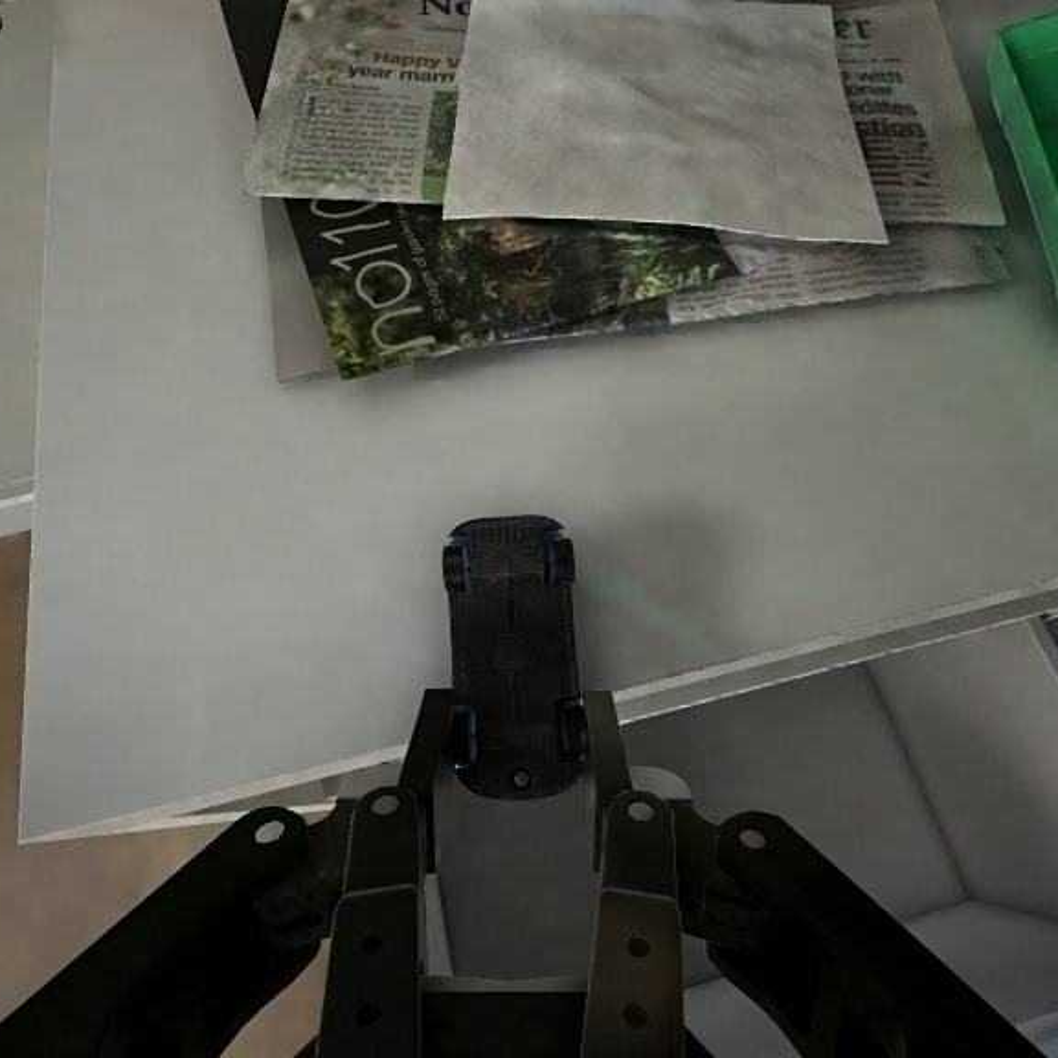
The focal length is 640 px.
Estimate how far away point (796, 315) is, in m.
0.236
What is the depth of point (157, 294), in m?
0.236
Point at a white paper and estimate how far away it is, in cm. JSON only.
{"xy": [597, 85], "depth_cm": 23.1}
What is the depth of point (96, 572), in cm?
19.5
